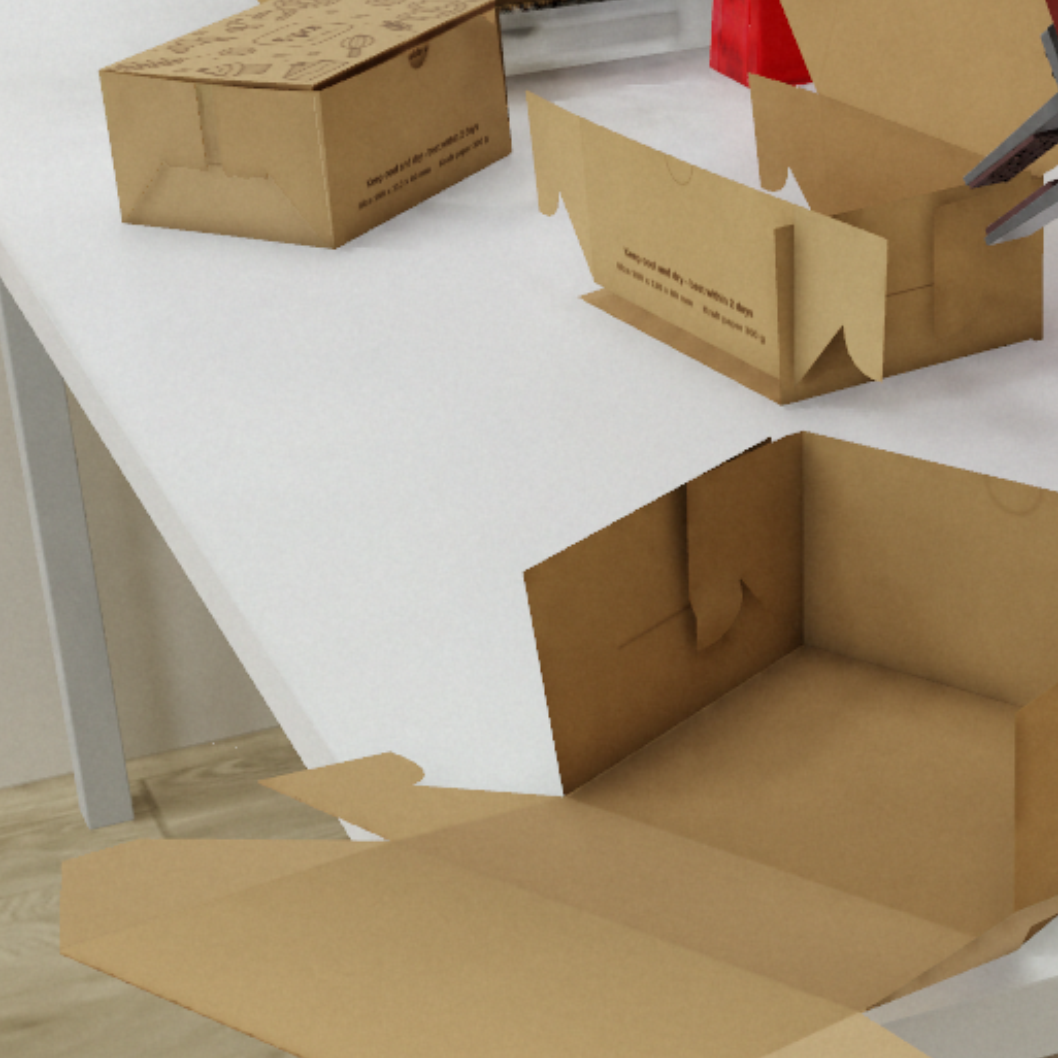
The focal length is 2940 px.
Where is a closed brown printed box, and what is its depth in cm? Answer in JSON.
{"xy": [287, 71], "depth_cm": 137.1}
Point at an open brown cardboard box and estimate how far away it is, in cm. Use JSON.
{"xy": [865, 687], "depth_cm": 95.4}
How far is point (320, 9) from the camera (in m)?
1.480
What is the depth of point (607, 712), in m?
0.908
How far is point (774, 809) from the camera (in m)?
0.885
